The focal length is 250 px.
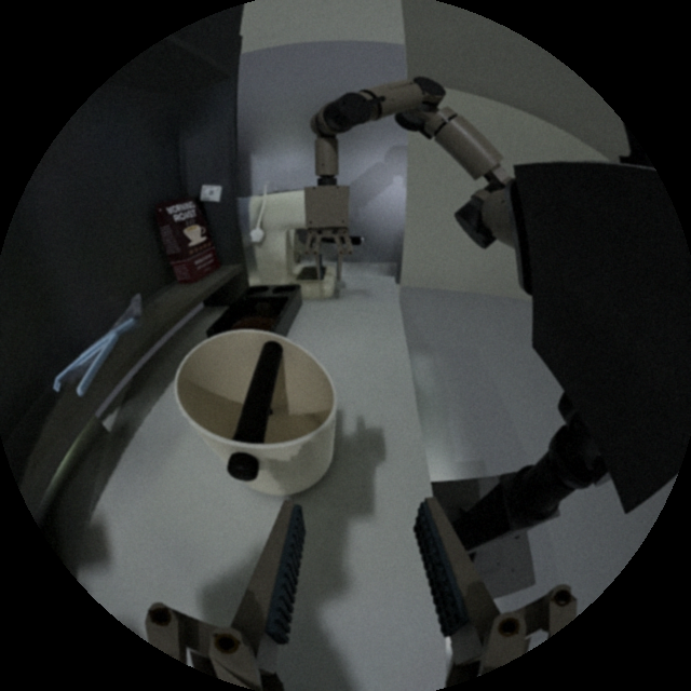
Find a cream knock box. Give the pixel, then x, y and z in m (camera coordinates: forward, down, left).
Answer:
(248, 375), at (0.289, 0.037, 0.120)

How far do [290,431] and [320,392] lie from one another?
2.80 inches

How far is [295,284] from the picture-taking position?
0.624 m

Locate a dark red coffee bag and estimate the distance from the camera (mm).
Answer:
(185,225), 428 mm

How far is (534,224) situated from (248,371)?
38.5cm

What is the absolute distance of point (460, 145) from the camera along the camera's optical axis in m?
0.353

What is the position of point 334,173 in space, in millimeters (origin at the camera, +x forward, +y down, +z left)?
(365, -308, 20)

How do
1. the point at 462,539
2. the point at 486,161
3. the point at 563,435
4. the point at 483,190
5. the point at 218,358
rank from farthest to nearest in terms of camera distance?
the point at 462,539 → the point at 483,190 → the point at 486,161 → the point at 563,435 → the point at 218,358

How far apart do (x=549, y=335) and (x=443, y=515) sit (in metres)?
0.300

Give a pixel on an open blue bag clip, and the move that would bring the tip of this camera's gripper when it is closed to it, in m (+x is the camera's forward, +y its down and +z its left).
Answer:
(95, 366), offset (0.126, -0.042, 0.347)

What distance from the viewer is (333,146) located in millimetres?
333

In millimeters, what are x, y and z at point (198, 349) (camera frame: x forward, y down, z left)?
(223, 4, 152)

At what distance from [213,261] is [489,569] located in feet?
4.077

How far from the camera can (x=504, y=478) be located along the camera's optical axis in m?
0.393

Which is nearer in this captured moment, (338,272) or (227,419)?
(227,419)

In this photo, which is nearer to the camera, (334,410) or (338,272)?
(334,410)

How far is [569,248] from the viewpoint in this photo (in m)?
0.152

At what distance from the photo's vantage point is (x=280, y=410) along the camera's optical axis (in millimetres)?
330

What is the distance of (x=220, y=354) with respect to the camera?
252mm

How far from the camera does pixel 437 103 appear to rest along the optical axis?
1.054 ft

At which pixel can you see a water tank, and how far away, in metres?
(246, 241), 0.569 metres
